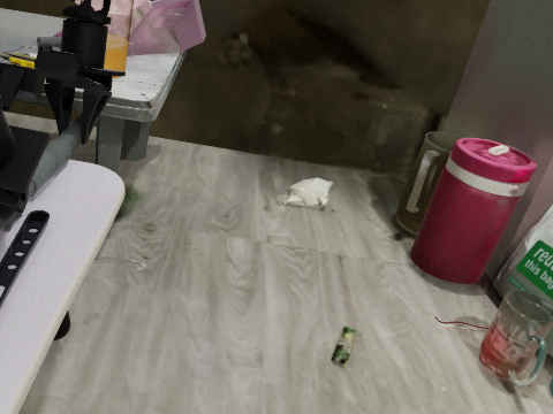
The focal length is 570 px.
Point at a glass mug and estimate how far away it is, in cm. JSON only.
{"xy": [505, 332], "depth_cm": 81.8}
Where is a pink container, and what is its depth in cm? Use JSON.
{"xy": [482, 184], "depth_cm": 96.1}
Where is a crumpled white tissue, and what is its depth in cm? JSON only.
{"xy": [310, 194], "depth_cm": 124.7}
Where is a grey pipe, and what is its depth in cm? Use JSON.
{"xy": [69, 133], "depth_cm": 73.2}
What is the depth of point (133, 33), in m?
1.064
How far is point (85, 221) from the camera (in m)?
0.611
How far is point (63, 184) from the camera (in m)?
0.675
